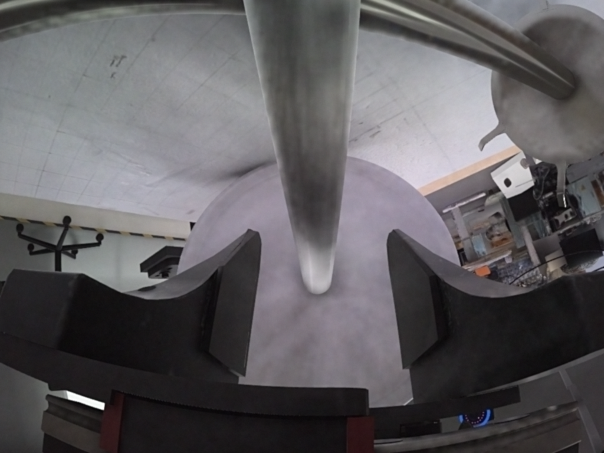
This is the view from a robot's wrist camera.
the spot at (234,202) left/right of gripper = Left.
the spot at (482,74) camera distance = 18.9 centimeters.
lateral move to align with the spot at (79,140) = Left: 15.0 centimeters.
